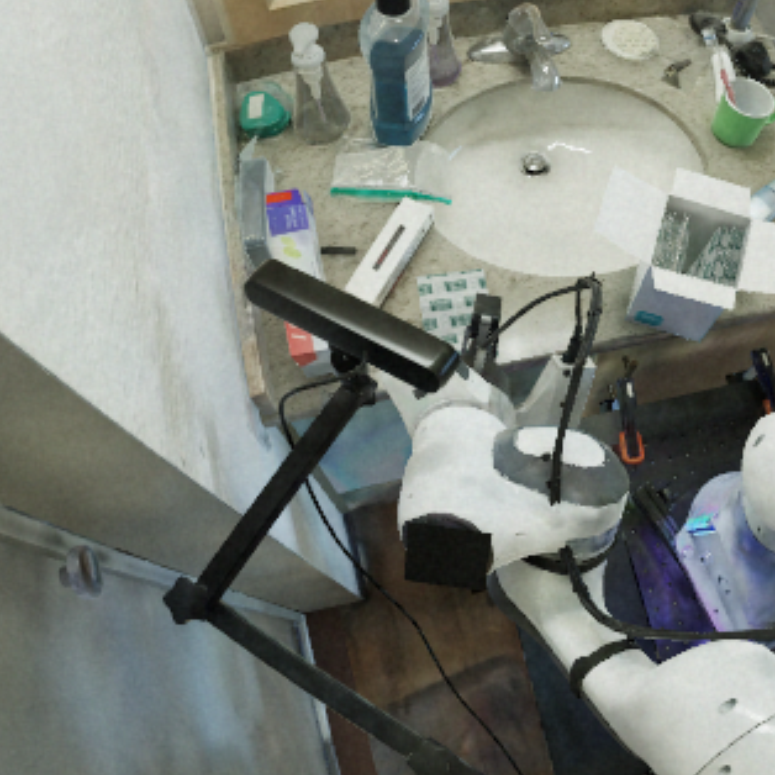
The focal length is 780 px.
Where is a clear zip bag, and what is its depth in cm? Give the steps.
Location: (415, 176)
Opposite edges: (333, 170), (451, 173)
Size in the image = √((451 - 333)² + (173 - 170)²) = 118 px
Physical size ≈ 16.3 cm
Depth = focal length · physical size / size in the image = 780 · 16.3 / 118 = 107.7 cm
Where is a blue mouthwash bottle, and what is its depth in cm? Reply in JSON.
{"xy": [401, 60], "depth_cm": 84.3}
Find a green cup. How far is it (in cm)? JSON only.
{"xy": [724, 122], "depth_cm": 99.0}
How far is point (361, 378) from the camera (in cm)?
59.3
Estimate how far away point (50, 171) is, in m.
0.38
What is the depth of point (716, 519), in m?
0.83
